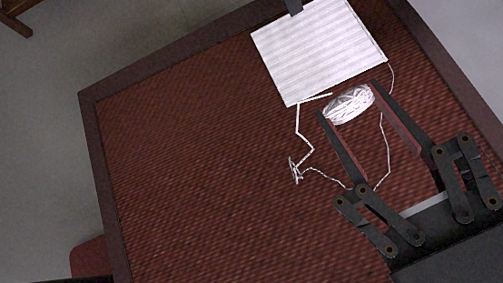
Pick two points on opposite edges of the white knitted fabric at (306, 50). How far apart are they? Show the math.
Actual size ≈ 17.2 cm
Edges: (268, 70), (362, 23)
Size in pixels = √((362 − 268)² + (70 − 23)²) = 105 px
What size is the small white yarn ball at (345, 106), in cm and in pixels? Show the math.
Actual size ≈ 4.2 cm
Edges: (329, 117), (371, 89)
Size in pixels = √((371 − 329)² + (117 − 89)²) = 50 px
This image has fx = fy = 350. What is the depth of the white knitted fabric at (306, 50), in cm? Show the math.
Depth = focal length × actual size ÷ size in pixels = 350 × 17.2 ÷ 105 = 57.3 cm
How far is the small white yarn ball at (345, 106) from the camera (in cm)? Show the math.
Depth = focal length × actual size ÷ size in pixels = 350 × 4.2 ÷ 50 = 29.4 cm
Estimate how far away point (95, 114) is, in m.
0.705
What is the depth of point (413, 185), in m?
0.485
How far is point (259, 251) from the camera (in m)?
0.522
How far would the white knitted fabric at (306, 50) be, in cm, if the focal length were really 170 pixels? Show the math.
Depth = focal length × actual size ÷ size in pixels = 170 × 17.2 ÷ 105 = 27.8 cm
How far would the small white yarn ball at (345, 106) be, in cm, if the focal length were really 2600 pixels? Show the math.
Depth = focal length × actual size ÷ size in pixels = 2600 × 4.2 ÷ 50 = 218.4 cm
